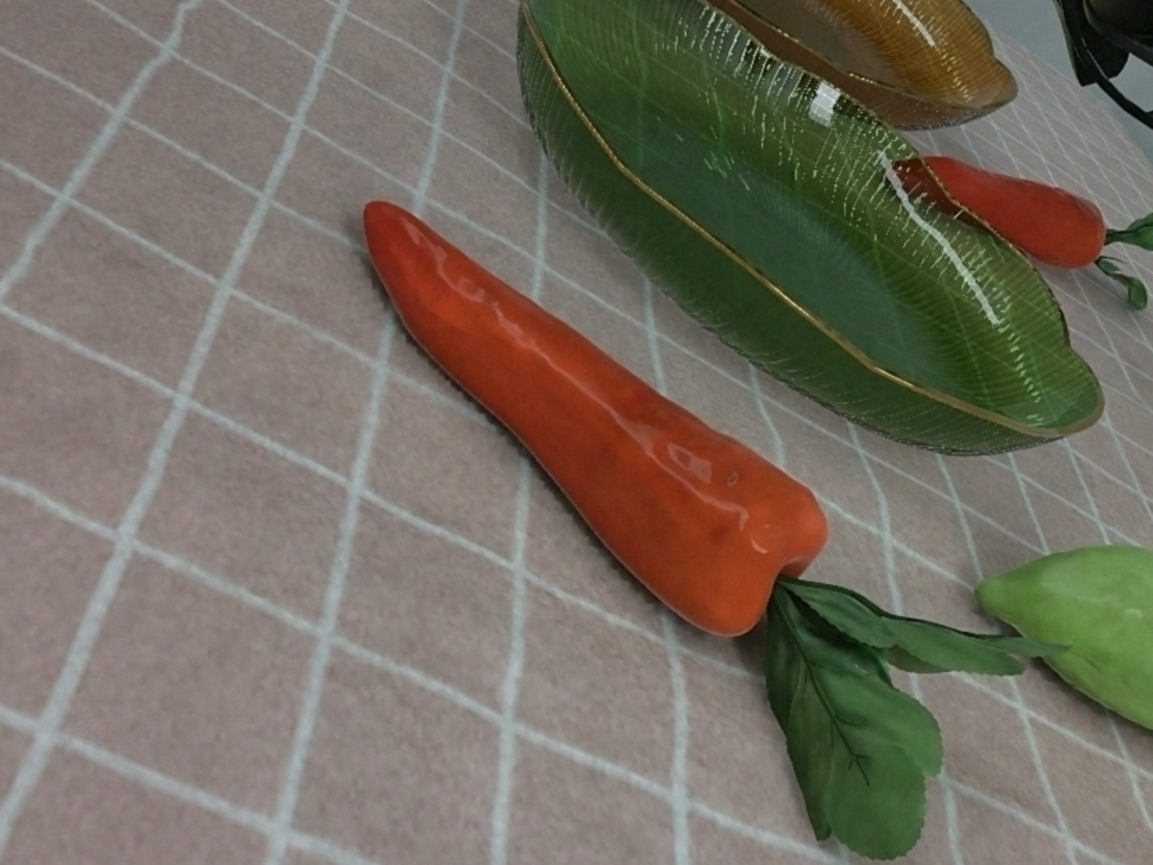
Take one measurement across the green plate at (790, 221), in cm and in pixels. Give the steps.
Real size ≈ 23.9 cm
Edge pixels: (517, 17), (1073, 434)
Size in the image = √((1073 - 517)² + (434 - 17)²) = 695 px
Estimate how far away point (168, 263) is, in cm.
36.7
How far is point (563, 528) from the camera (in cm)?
38.2
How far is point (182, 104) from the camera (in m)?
0.42
